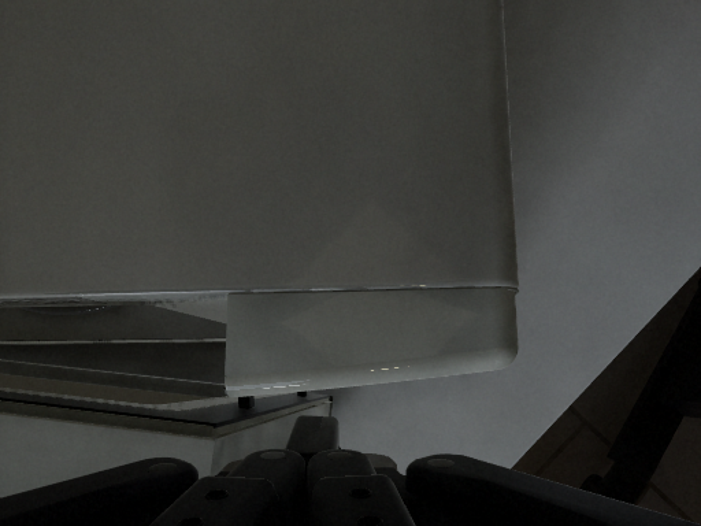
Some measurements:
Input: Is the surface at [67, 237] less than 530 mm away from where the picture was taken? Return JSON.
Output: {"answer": true}
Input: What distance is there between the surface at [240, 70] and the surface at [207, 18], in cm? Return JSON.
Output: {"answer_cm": 2.7}
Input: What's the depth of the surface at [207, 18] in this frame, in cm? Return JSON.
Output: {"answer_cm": 22.2}
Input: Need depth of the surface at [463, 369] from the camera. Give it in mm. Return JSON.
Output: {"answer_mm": 190}
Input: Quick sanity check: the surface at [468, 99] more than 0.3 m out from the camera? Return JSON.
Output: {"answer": false}
